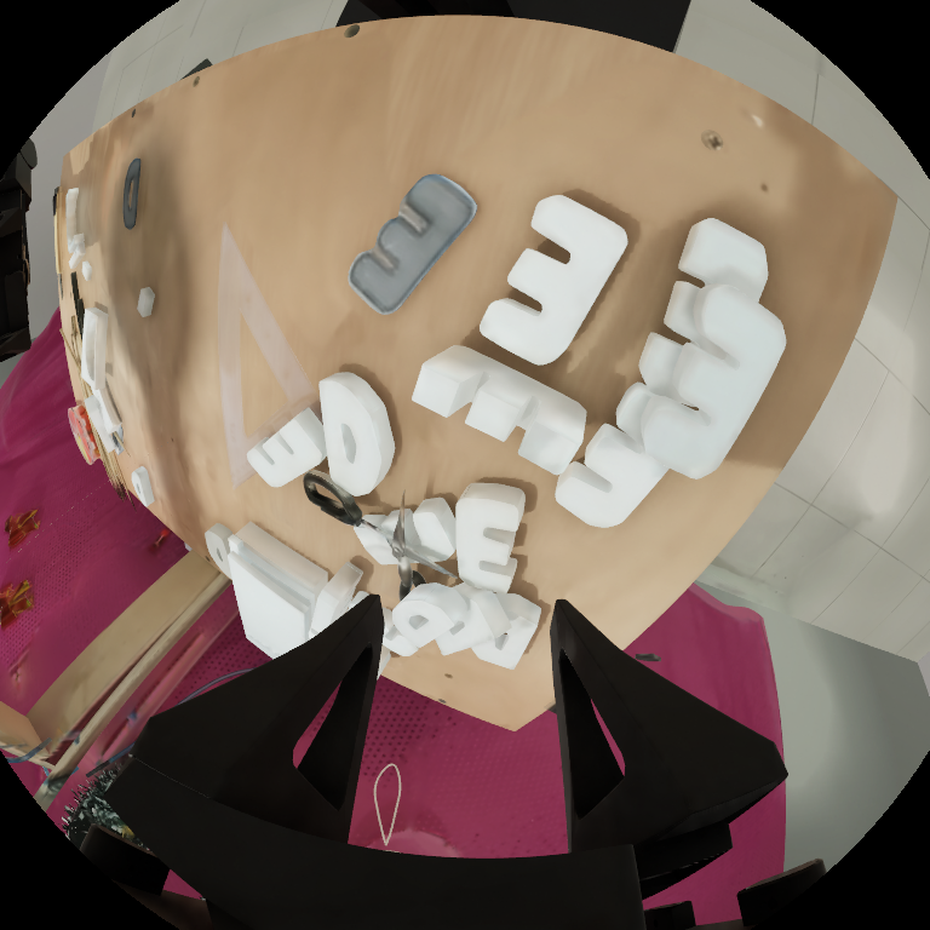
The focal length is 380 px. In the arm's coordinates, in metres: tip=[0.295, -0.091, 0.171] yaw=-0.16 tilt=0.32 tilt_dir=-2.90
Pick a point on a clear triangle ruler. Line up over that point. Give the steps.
Clear triangle ruler: pixel (281, 359)
Where the gripper would land: (527, 469)
Gap right in the picture ≈ -0.144 m
Gap up in the picture ≈ 0.047 m
Picture right, in the arm's axes = (cos(yaw), sin(yaw)) = (cos(-0.16), sin(-0.16)) = (0.987, -0.159)
Picture up, in the arm's axes = (-sin(yaw), cos(yaw)) = (0.159, 0.987)
Move = gap right · picture right + gap up · picture up = -0.144 · (0.987, -0.159) + 0.047 · (0.159, 0.987) = (-0.135, 0.069) m
Goal = tip + move = (0.295, -0.091) + (-0.135, 0.069) = (0.160, -0.022) m
Length of the move = √((-0.135)² + 0.069²) = 0.152 m
Lined up before moving (within 0.02 m)? 0.152 ≥ 0.02, so no
